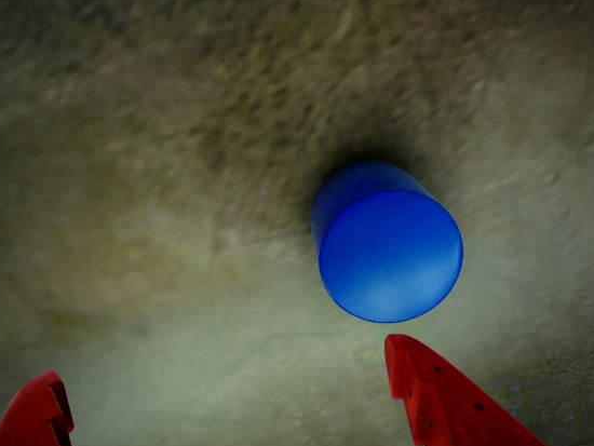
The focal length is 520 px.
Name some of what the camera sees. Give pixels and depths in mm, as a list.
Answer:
- blue cylinder [391, 248]: 130 mm

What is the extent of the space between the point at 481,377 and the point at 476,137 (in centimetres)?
8.6

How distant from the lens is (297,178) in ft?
0.52

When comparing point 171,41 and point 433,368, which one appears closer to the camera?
point 433,368

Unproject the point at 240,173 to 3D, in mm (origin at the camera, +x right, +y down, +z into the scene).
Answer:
(-17, -15, 158)

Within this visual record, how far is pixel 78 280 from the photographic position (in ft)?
0.55

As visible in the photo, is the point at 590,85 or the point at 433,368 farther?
the point at 590,85

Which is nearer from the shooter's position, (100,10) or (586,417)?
(100,10)

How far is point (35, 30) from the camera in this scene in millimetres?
143

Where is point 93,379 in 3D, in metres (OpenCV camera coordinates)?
(-0.070, 0.054, 0.179)

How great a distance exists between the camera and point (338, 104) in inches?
5.99

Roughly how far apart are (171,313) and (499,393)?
4.72 inches

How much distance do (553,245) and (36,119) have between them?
0.541ft

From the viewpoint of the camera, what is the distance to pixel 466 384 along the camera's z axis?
8.3 cm

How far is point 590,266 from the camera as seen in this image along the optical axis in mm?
173

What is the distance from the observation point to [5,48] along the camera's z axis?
0.472 ft

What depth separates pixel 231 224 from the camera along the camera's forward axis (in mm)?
163

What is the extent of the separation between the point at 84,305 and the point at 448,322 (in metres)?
0.12
